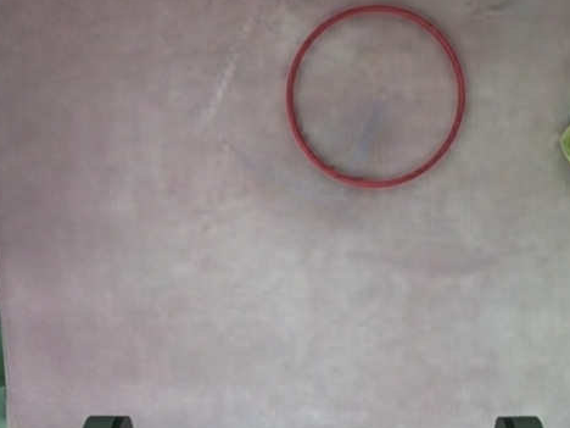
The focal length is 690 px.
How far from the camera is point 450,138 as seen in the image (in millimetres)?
444

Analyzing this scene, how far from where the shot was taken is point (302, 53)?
0.443 m

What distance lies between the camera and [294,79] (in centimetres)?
44.6

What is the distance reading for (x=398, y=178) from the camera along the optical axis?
449mm
